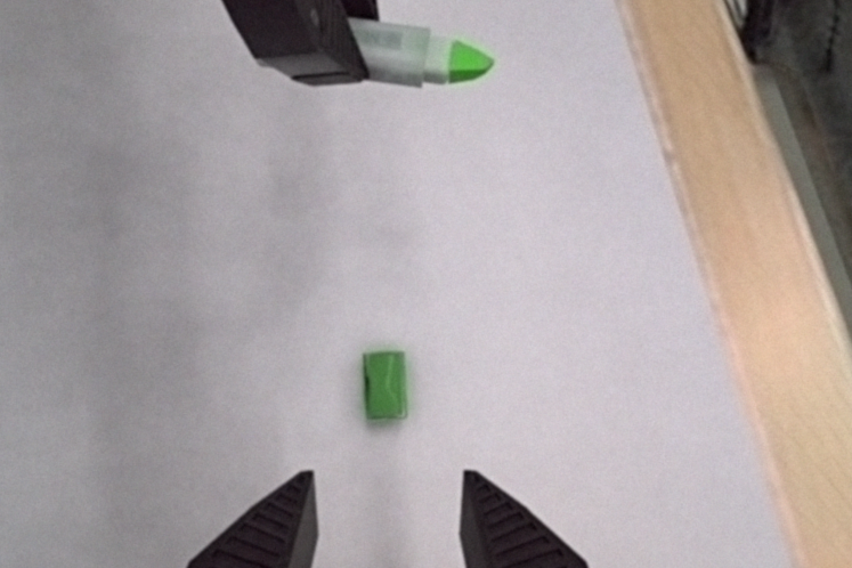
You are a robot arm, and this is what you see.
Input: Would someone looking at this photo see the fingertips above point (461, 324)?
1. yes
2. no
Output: 2
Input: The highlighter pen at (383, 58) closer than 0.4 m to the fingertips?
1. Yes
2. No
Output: 1
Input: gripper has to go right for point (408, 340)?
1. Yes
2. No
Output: 1
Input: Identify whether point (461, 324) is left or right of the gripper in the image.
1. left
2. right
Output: 2
